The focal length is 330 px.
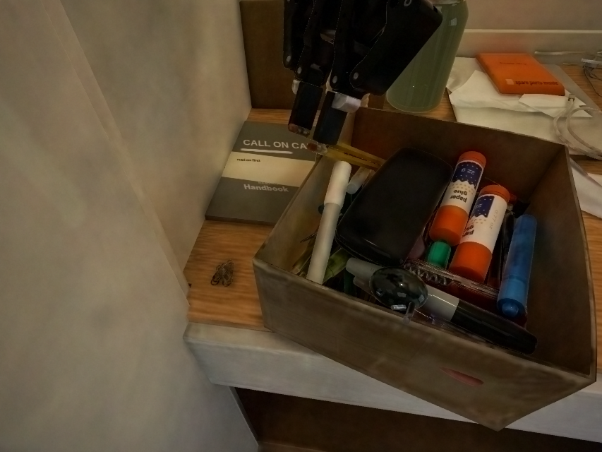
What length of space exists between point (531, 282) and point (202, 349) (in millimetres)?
300

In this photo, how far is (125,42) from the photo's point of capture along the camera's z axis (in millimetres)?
222

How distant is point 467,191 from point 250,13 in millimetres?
382

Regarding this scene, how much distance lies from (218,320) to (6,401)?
7.01 inches

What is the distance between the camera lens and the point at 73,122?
153 millimetres

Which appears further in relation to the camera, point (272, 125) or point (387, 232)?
point (272, 125)

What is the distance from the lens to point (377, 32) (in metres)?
0.231

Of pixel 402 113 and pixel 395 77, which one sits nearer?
pixel 395 77

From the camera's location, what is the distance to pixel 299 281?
0.697 ft

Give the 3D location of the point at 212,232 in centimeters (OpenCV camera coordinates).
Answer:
(-10.4, 0.7, 37.9)

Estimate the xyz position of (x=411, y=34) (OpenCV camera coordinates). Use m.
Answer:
(0.066, -0.114, 0.200)

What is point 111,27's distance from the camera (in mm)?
207

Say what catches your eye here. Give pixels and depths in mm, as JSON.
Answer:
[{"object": "blue marker", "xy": [522, 262], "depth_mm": 255}, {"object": "black eyeglass case", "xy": [412, 194], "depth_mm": 296}, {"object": "long yellow pencil", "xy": [375, 159], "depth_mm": 344}, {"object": "tangled cables", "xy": [591, 63], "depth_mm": 622}, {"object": "white marker", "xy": [324, 249], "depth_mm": 263}]

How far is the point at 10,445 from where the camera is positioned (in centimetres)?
13.9

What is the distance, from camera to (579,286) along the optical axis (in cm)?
21.5

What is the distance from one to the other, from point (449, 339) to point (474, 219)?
0.143 m

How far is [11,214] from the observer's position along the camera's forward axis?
0.128 m

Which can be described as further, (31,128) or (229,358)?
(229,358)
